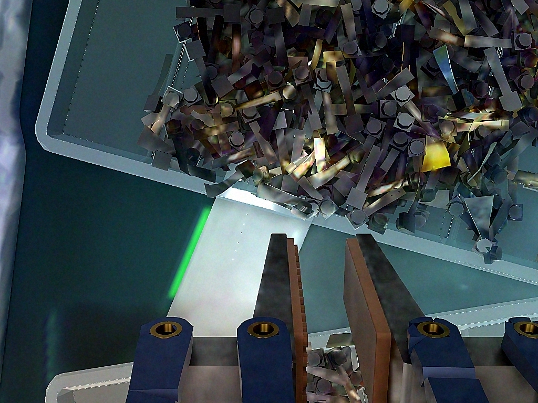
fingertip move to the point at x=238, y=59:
2.9 centimetres to the left; 4.9 centimetres up; 11.7 centimetres forward
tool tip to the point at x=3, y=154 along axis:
12.5 centimetres
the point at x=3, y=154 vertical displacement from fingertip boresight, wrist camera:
0.4 centimetres up
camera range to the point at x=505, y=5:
25.8 centimetres
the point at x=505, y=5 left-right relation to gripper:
right
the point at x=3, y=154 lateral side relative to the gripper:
left
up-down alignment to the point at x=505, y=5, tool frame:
7.2 centimetres up
